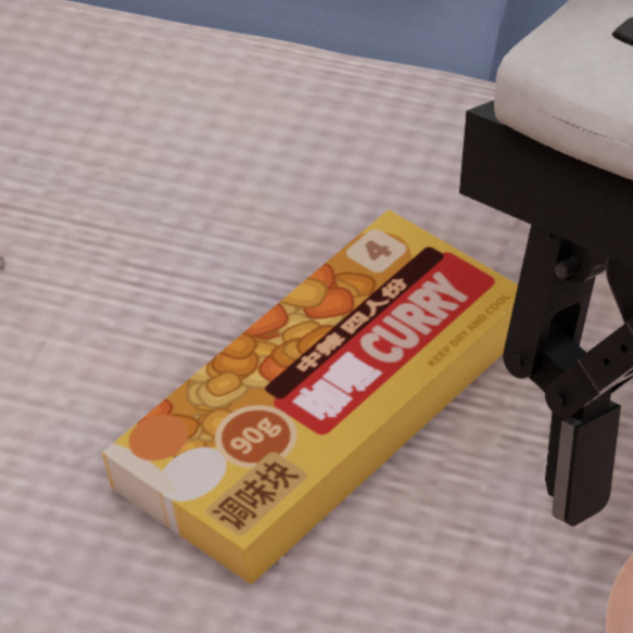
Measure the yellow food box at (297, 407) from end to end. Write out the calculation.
True size ≈ 15.1 cm
Endpoints: (167, 527), (465, 254)
Size in pixels = √((465 - 167)² + (527 - 254)²) = 404 px
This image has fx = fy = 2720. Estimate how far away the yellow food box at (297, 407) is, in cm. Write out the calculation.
Depth = focal length · true size / size in pixels = 2720 · 15.1 / 404 = 101.7 cm
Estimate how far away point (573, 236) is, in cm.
73.5
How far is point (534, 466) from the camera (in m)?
0.955
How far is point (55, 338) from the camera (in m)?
1.007
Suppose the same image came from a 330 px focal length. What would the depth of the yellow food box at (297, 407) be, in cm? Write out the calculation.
Depth = focal length · true size / size in pixels = 330 · 15.1 / 404 = 12.3 cm
